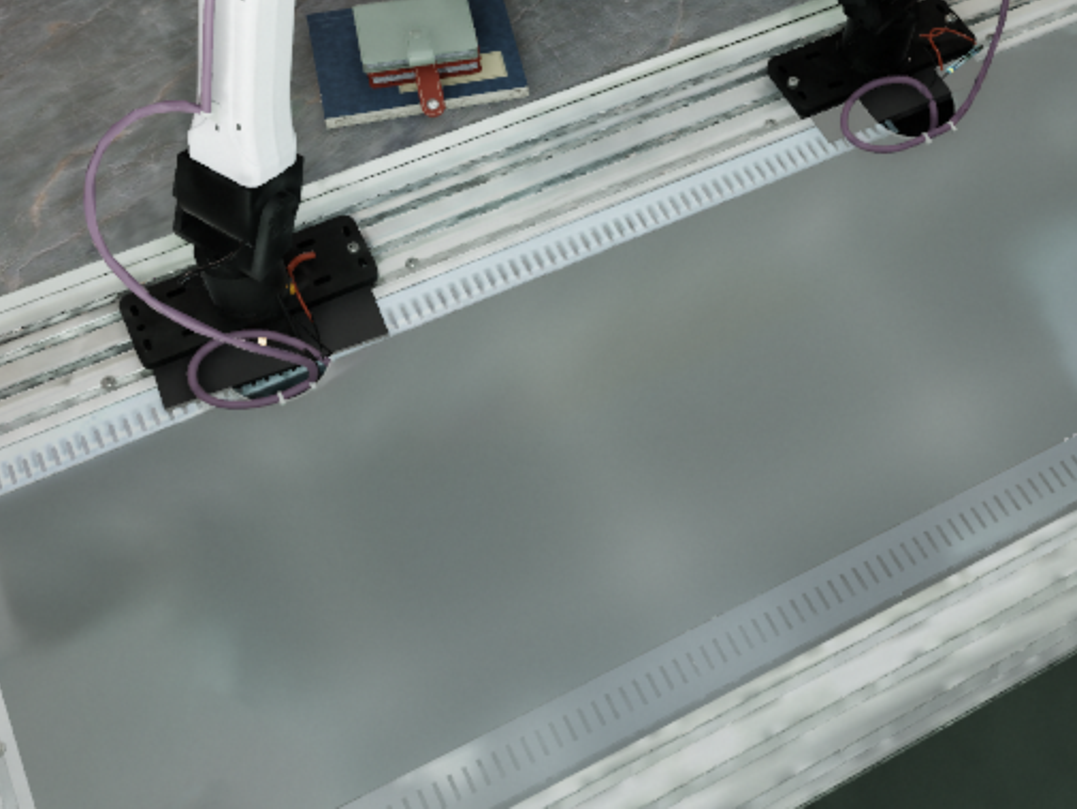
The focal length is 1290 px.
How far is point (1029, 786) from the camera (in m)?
1.660
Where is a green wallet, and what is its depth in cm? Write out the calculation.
Pixel: (384, 48)
Endpoints: (358, 39), (473, 24)
Size in the image = √((473 − 358)² + (39 − 24)²) = 116 px
Real size ≈ 10.3 cm
Depth = focal length × real size / size in the image = 1290 × 10.3 / 116 = 114.5 cm
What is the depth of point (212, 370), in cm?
102.0
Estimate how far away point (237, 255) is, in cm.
94.5
